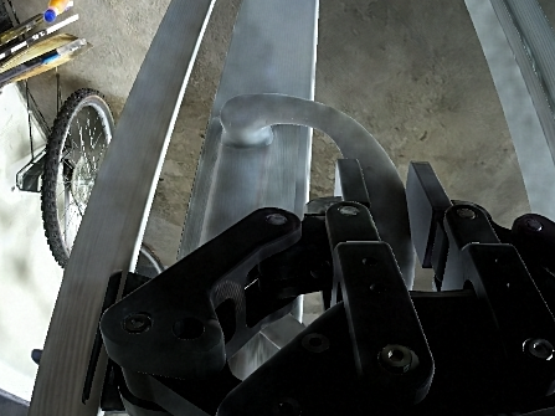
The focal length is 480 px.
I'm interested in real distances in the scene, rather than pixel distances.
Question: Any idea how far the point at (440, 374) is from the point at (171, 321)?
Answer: 0.049 m.

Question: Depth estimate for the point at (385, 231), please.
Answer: 0.156 m.

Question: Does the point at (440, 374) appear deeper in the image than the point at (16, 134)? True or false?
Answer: False.

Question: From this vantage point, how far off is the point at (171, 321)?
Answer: 0.085 m.

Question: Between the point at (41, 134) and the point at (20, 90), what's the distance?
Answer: 0.234 m.

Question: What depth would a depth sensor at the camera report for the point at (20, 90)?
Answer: 1.650 m.

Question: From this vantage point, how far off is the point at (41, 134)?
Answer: 1.826 m.

